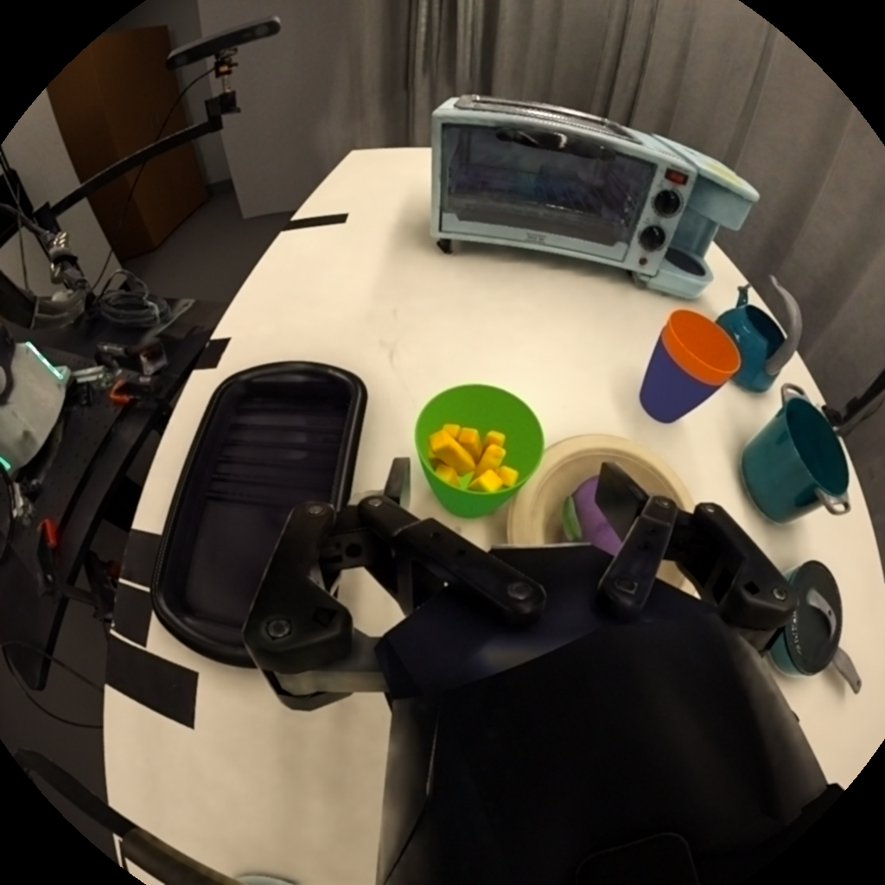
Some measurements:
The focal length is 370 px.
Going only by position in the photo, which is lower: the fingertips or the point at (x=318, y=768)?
The point at (x=318, y=768)
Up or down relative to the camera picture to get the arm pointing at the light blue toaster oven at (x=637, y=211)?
Up
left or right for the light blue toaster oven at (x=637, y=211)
Right
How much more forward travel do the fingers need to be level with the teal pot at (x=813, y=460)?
0.080 metres
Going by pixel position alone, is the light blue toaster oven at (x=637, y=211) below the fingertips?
No
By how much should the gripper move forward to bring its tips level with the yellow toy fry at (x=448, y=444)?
0.036 metres
